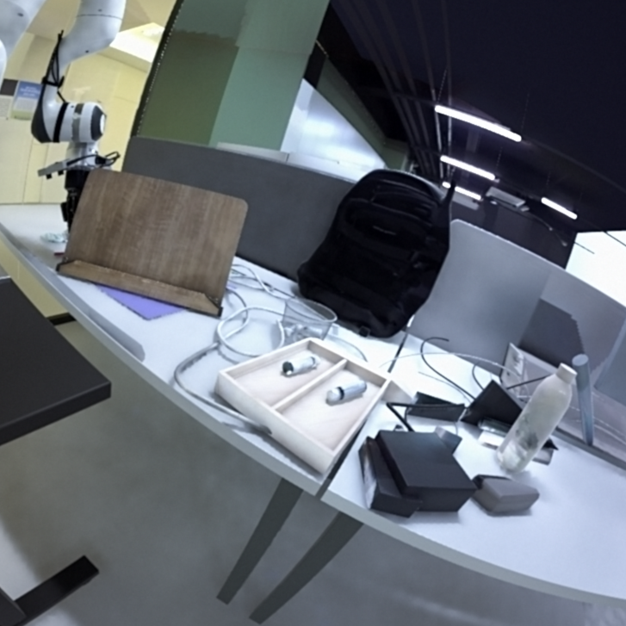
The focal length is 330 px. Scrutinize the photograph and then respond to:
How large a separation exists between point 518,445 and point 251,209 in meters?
1.106

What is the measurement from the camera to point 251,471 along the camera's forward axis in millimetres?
1199

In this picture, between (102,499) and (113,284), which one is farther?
(102,499)

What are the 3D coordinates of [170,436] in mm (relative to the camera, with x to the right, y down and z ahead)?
(-564, 508, 1203)

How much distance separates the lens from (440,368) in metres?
0.861

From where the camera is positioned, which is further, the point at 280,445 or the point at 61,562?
the point at 61,562

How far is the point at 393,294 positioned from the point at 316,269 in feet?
0.817

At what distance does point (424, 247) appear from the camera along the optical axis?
0.878 meters

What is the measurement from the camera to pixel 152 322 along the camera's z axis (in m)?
0.575

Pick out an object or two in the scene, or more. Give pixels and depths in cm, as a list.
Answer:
- purple sheet (143, 302): 62.4 cm
- black backpack (385, 225): 90.3 cm
- brown wooden book stand (164, 255): 66.1 cm
- black box (413, 467): 37.2 cm
- drinking bottle (543, 401): 45.7 cm

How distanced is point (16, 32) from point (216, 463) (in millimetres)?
1423

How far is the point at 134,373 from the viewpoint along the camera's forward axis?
146.1 centimetres

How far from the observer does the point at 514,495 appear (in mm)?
382

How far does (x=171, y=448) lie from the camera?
1.147m

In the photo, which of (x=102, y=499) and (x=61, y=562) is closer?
(x=61, y=562)

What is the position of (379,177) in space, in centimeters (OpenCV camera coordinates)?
(20.6, -40.1, 93.1)

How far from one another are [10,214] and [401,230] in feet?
4.527

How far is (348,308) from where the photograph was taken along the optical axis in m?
0.892
